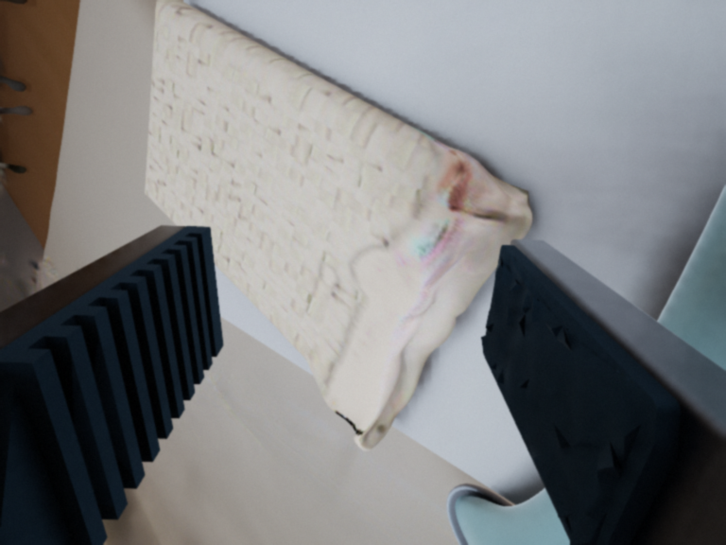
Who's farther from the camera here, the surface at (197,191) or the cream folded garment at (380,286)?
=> The surface at (197,191).
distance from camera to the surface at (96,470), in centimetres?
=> Approximately 4.2 cm.
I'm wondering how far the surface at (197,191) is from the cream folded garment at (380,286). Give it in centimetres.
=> Approximately 14.5 cm.
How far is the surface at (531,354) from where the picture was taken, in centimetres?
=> Approximately 5.5 cm.
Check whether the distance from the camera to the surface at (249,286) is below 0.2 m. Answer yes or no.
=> No.
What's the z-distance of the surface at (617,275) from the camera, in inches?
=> Approximately 6.1 in.
